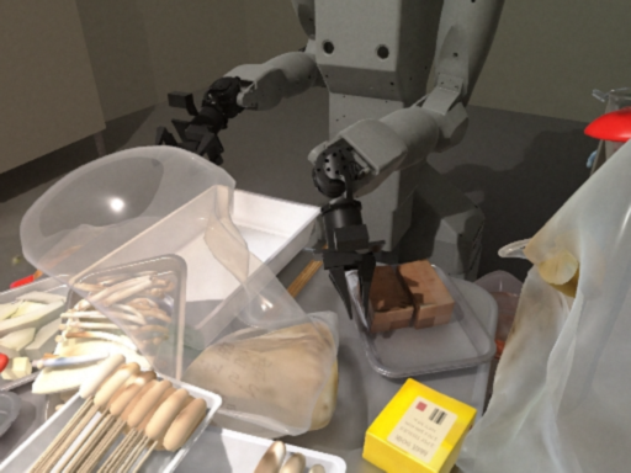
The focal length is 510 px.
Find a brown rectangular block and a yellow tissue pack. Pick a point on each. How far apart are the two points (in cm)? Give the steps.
Brown rectangular block: at (391, 277), depth ≈ 83.7 cm
Yellow tissue pack: at (415, 429), depth ≈ 58.7 cm
Difference across the image ≈ 15.3 cm
Depth difference = 83.7 − 58.7 = 25.0 cm
Distance = √(difference across the image² + depth difference²) = √(15.3² + 25.0²) = 29.3 cm
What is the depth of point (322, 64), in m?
1.082
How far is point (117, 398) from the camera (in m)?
0.545
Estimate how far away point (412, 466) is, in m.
0.561
